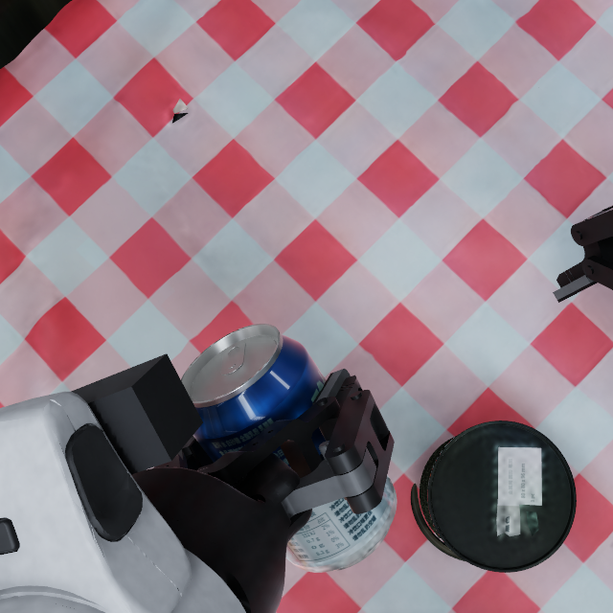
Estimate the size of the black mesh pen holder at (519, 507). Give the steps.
Actual span ~ 8.7 cm
Edge pixels: (431, 455), (566, 537)
Span in the image = sqrt((566 - 431)**2 + (537 - 455)**2) = 158 px
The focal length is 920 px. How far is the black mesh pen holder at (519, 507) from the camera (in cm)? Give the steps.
Distance = focal length * actual span / span in the image = 920 * 8.7 / 158 = 50.7 cm
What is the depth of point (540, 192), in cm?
63.3
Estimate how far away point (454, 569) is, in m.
0.593
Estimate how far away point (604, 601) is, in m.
0.587
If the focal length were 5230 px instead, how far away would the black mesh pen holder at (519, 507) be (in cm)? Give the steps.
Distance = focal length * actual span / span in the image = 5230 * 8.7 / 158 = 288.0 cm
